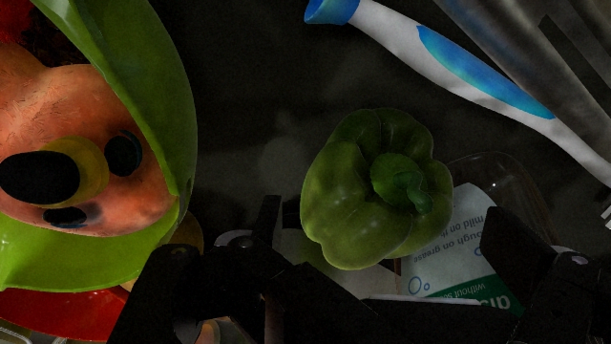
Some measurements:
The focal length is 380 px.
For my lab report, what is the width of the green toy pepper? Measure in meters. Reply in plain English.
Answer:
Around 0.075 m, I'd say.
How far away from the viewer does the green toy pepper sit? Measure in meters. Reply in plain English.
Answer:
I'd estimate 0.184 m.
how far away is the dish brush from the camera in this shot
Measure in meters. Reply in plain English.
Answer:
The camera is 0.171 m from the dish brush.
